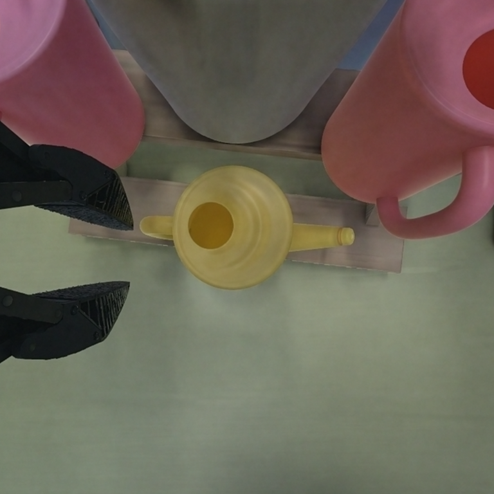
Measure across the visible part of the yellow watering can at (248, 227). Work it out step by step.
Real size ≈ 9.3 cm
Endpoints: (212, 286), (276, 184)
Size in pixels = √((276 − 212)² + (286 − 184)²) = 120 px
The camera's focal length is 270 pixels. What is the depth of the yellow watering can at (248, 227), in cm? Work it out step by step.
Depth = focal length × real size ÷ size in pixels = 270 × 9.3 ÷ 120 = 20.9 cm
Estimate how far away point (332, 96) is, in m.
0.240
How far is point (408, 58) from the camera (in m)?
0.121
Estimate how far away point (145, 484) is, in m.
0.367
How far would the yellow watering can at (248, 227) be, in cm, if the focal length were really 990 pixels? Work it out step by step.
Depth = focal length × real size ÷ size in pixels = 990 × 9.3 ÷ 120 = 76.7 cm
